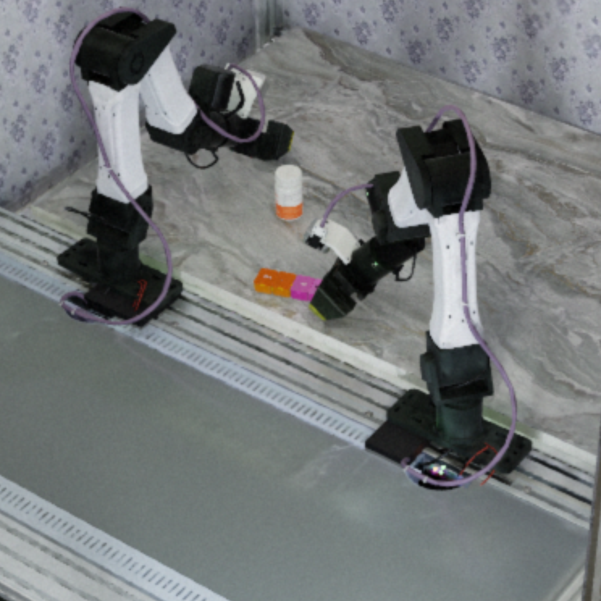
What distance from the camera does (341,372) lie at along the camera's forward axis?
2738 millimetres

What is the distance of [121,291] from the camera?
9.327 ft

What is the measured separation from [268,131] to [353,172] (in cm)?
17.8

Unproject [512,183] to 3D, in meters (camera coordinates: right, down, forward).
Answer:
(0.346, -0.191, 3.086)

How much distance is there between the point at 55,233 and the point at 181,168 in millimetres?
257

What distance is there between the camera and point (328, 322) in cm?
281.3

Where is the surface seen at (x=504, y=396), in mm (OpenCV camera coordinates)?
(288, 135, 2675)

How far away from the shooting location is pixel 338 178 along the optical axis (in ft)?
10.19

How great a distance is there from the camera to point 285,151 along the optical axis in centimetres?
304.7

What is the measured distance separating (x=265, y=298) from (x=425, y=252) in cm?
26.9

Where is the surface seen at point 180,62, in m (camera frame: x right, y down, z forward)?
(-0.213, -0.421, 3.356)

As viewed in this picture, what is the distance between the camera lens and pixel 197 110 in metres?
2.86

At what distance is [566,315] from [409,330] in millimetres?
236

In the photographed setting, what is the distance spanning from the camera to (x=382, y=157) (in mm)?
3152

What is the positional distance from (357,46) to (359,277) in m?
0.80

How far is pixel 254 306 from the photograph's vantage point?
9.365 ft

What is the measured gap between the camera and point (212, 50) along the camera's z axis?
342.4 centimetres
